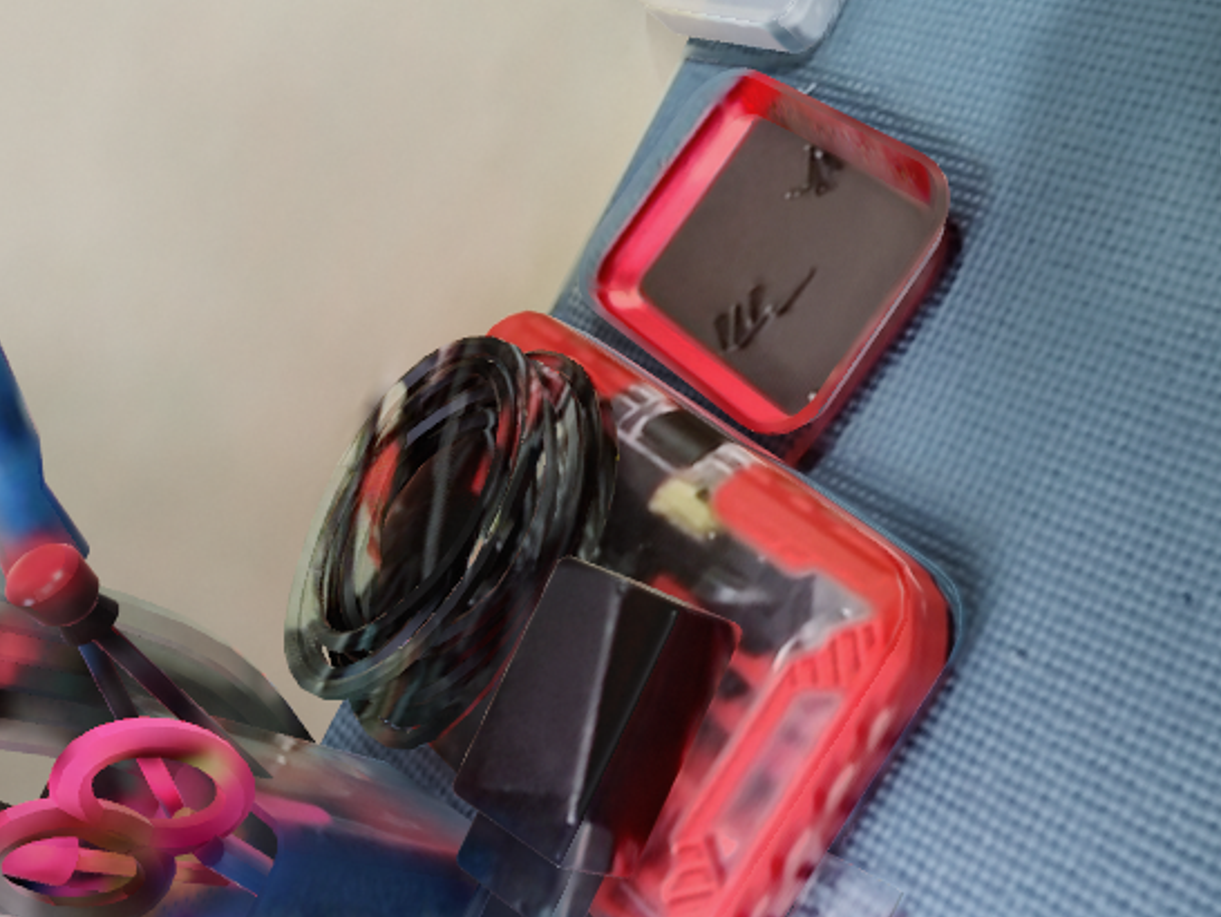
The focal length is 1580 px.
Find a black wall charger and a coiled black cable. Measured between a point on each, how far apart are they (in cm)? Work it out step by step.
Black wall charger: at (582, 665), depth ≈ 36.4 cm
Coiled black cable: at (434, 502), depth ≈ 42.3 cm
Gap in the image plane ≈ 6.0 cm
Depth gap = 42.3 − 36.4 = 5.9 cm
Total distance = √(gap in the image plane² + depth gap²) = √(6.0² + 5.9²) = 8.4 cm
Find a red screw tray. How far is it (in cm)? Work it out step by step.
Location: (781, 229)
Opposite edges: (675, 373), (850, 116)
Span in pixels = √((850 − 675)² + (373 − 116)²) = 311 px
True span ≈ 8.5 cm
Distance = focal length × true span ÷ span in pixels = 1580 × 8.5 ÷ 311 = 43.2 cm
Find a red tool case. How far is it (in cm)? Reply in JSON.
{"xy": [821, 625], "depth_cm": 36.8}
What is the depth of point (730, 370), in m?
0.439
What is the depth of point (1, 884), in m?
0.314
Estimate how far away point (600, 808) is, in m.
0.353
